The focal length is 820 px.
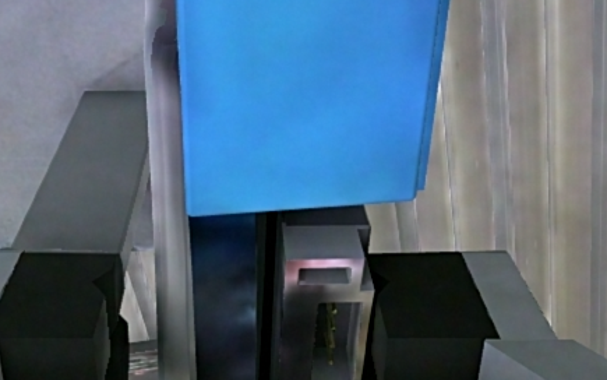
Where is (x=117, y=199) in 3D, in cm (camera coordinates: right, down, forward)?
(-5.4, 0.3, 23.7)

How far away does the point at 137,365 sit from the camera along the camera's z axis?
0.36 metres

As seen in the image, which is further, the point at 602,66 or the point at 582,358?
the point at 602,66

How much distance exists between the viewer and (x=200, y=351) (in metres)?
0.08

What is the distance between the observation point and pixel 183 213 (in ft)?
0.24

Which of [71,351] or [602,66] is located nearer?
[71,351]

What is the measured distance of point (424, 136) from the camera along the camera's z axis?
2.69 inches

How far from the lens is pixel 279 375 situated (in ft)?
0.26

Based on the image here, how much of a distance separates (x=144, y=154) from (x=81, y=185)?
0.088ft

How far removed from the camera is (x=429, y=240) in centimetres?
35.8

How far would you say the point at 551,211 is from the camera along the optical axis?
35.8 centimetres

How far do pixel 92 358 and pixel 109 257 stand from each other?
0.044ft

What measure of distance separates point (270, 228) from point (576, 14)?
0.26m

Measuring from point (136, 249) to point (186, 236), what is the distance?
27.8 cm

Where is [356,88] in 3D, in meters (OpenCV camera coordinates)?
(0.004, -0.008, 0.064)

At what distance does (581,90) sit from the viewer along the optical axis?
1.079 ft

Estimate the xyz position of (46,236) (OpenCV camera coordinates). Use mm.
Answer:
(-70, 13, 218)

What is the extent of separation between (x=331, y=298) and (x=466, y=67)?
26.0 centimetres

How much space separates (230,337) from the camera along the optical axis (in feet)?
0.25

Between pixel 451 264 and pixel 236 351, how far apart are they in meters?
0.02
